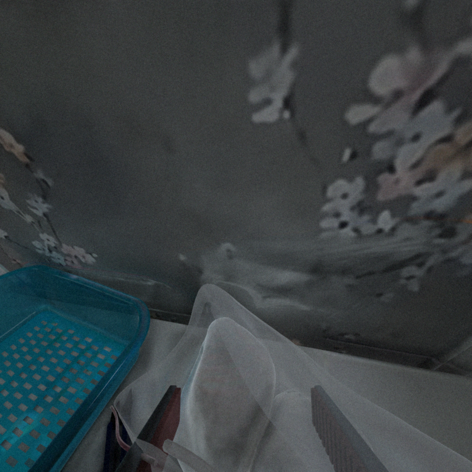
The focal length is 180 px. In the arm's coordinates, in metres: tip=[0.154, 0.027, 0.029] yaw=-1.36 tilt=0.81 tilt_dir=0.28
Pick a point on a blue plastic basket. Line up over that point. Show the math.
Blue plastic basket: pixel (92, 314)
Going straight down, the gripper lands at: (245, 394)
Error right in the picture ≈ -0.233 m
Error up in the picture ≈ 0.115 m
Picture right, in the arm's axes = (cos(yaw), sin(yaw)) = (cos(-1.36), sin(-1.36)) = (0.209, -0.978)
Picture up, in the arm's axes = (-sin(yaw), cos(yaw)) = (0.978, 0.209)
Move = error right * picture right + error up * picture up = -0.233 * (0.209, -0.978) + 0.115 * (0.978, 0.209) = (0.064, 0.252) m
New position = tip + move = (0.154, 0.027) + (0.064, 0.252) = (0.218, 0.279) m
Distance to move = sqrt(0.064^2 + 0.252^2) = 0.260 m
Lined up before the move (within 0.02 m)? 0.260 >= 0.02, so no
